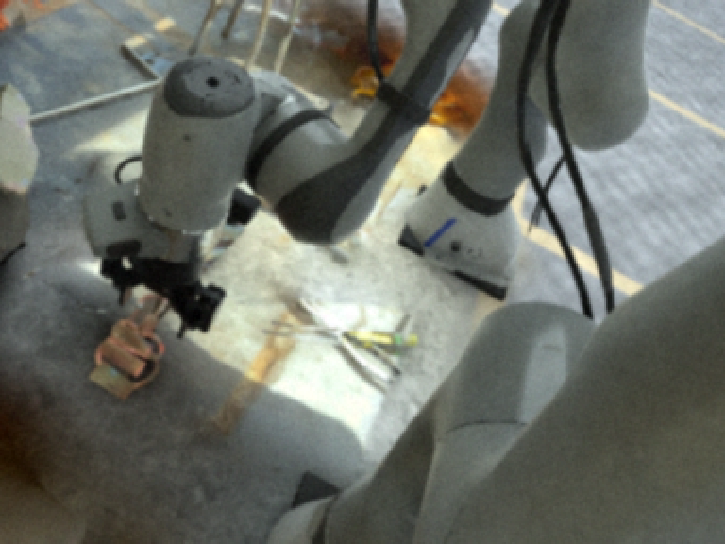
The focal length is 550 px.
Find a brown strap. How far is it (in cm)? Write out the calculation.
Pixel: (110, 373)
Edge pixels: (111, 329), (159, 358)
Size in the image = √((159 - 111)² + (358 - 329)²) = 56 px
True size ≈ 6.6 cm
Depth = focal length × true size / size in the image = 550 × 6.6 / 56 = 64.8 cm
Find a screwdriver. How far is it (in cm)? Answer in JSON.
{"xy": [386, 335], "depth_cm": 78.1}
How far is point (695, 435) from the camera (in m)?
0.201
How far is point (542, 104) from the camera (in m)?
0.724
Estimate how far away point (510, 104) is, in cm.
78.2
